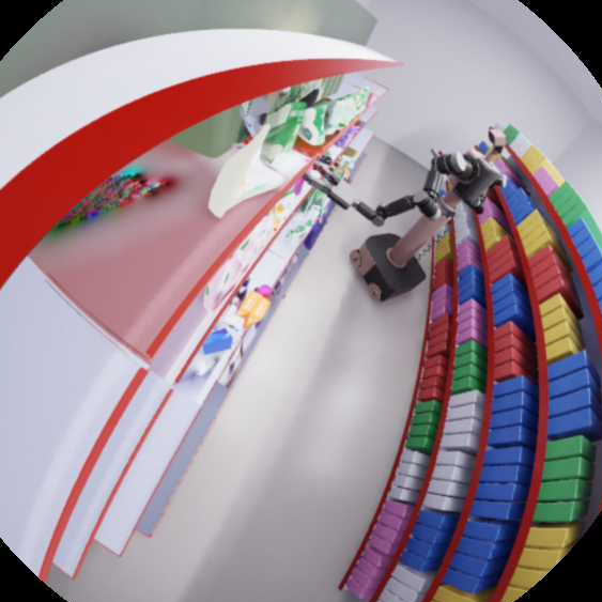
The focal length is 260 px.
- more distant: pixel <384, 484> or pixel <499, 401>: pixel <384, 484>
- pixel <430, 281> depth beyond pixel <229, 61>: 203.5 cm
- pixel <499, 401> ↔ pixel <276, 386> distance: 127.2 cm
- depth to pixel <508, 317>: 118.6 cm
- farthest of pixel <276, 386> and pixel <161, 43>: pixel <276, 386>
- Euclidean pixel <430, 281>–pixel <508, 317>: 115.2 cm
